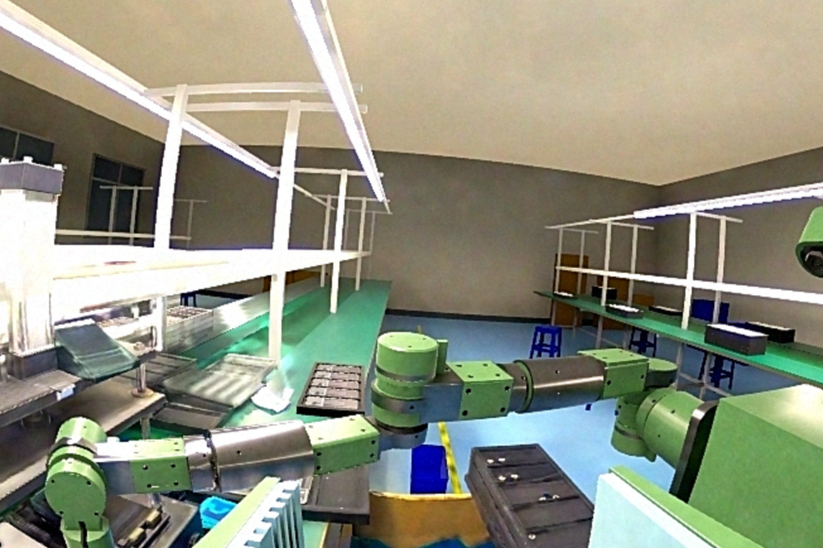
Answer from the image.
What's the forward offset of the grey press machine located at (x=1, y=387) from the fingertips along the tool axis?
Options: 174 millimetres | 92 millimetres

174 millimetres

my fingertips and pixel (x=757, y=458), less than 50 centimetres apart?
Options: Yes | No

Yes

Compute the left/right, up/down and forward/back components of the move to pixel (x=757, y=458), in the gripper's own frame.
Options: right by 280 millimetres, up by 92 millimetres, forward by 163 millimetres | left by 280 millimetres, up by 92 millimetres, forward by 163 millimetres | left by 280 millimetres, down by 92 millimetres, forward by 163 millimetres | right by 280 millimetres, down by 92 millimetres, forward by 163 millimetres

right by 280 millimetres, down by 92 millimetres, forward by 163 millimetres

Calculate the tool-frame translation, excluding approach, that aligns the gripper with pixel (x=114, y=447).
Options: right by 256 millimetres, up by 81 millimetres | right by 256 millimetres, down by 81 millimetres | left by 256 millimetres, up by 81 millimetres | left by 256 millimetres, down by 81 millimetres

left by 256 millimetres, down by 81 millimetres

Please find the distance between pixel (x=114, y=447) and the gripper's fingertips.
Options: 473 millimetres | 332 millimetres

332 millimetres

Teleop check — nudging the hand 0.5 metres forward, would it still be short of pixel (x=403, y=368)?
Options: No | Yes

No

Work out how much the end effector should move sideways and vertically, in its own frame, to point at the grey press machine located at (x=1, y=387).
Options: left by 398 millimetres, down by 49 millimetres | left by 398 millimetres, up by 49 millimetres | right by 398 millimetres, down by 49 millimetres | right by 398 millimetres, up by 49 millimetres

left by 398 millimetres, down by 49 millimetres

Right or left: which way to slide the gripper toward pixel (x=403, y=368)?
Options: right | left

left

